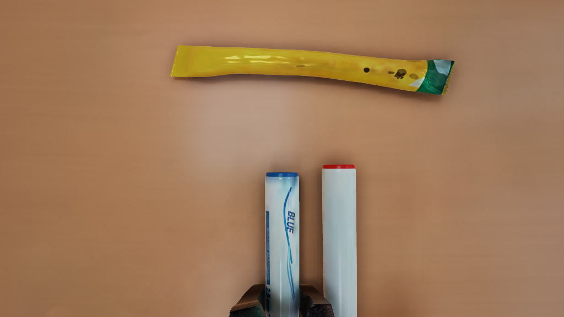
Please compare pixel (253, 281) and pixel (281, 209) and say which is nearer to the camera.
pixel (281, 209)
Not the pixel distance, the real one: how far is the red capped pen seen at (345, 203) from pixel (266, 296), in millimeters? Digits only.
62
What's the range from the camera to the red capped pen seen at (345, 203), in millimeters? Digits only.
113
Tell me the distance from the viewpoint to pixel (174, 24). Use millimeters. Digits only.
136
I'd like to know the distance between pixel (281, 209) and pixel (134, 182). Use millimeters. Digits only.
92
Depth of pixel (202, 182) from the viewer, in millimeters? Digits only.
132
